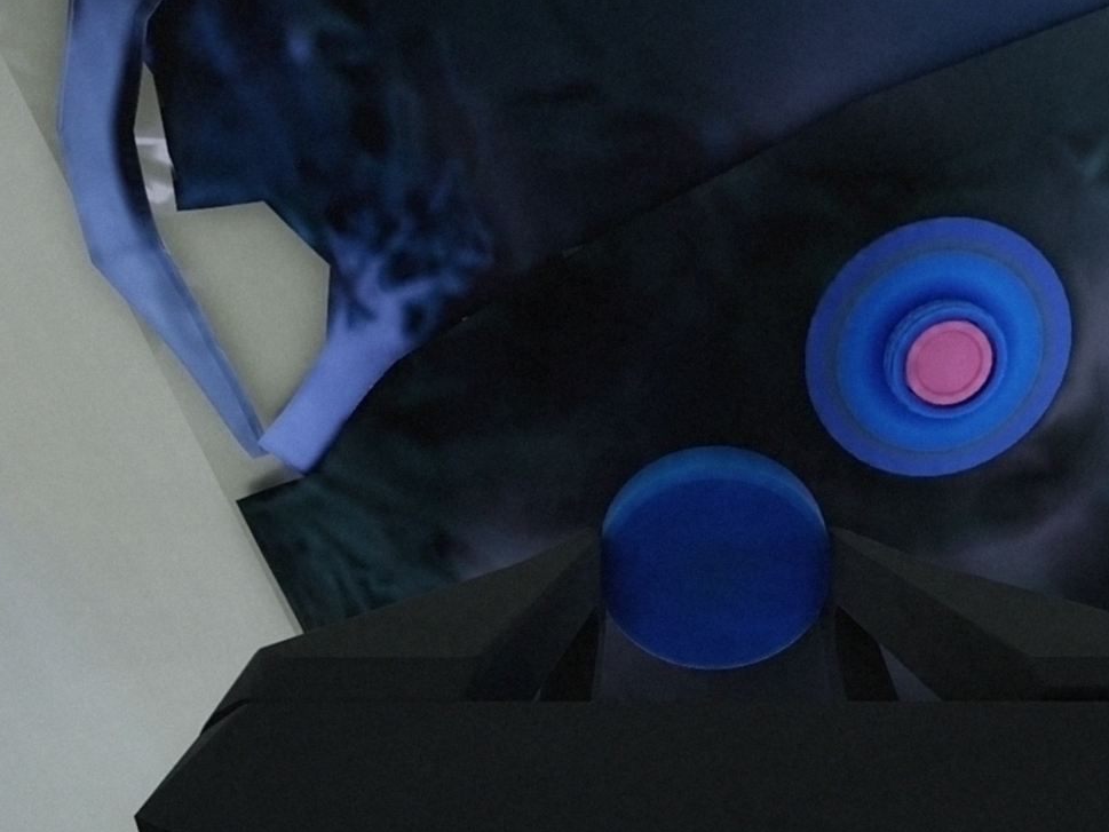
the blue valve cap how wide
~35 millimeters
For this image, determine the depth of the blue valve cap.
~131 millimeters
